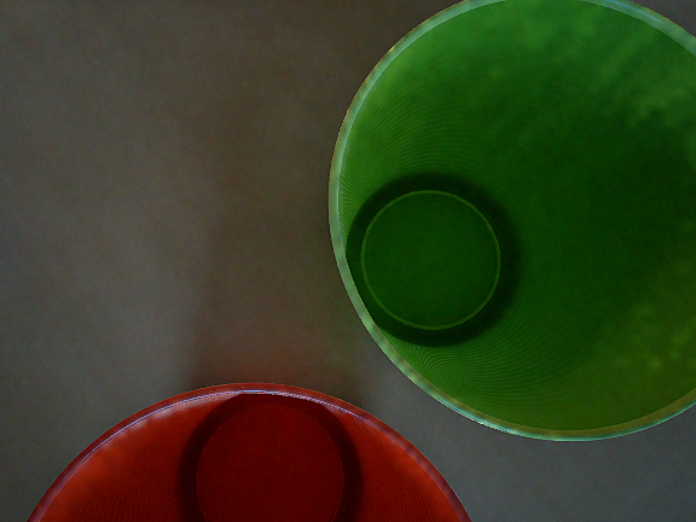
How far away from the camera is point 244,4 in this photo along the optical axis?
174mm

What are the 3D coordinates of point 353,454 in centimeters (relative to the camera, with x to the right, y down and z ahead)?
(0.1, 5.8, 16.0)

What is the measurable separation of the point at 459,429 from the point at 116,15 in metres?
0.172

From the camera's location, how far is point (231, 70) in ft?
0.562

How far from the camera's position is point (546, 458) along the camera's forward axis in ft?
0.553

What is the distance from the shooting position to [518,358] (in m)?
0.136

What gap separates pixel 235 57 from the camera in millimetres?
172

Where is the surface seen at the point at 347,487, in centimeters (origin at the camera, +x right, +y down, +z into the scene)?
(0.0, 6.8, 16.1)

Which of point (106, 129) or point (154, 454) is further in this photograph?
point (106, 129)

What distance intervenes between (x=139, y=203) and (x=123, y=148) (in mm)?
19

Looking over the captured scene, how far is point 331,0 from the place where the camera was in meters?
0.178

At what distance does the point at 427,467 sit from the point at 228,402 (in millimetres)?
90

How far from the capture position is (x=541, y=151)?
0.141m

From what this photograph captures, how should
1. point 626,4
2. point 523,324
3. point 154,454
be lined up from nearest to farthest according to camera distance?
1. point 626,4
2. point 154,454
3. point 523,324

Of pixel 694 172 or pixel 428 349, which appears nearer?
pixel 694 172

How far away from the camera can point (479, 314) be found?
171 mm

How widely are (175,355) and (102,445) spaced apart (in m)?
0.083
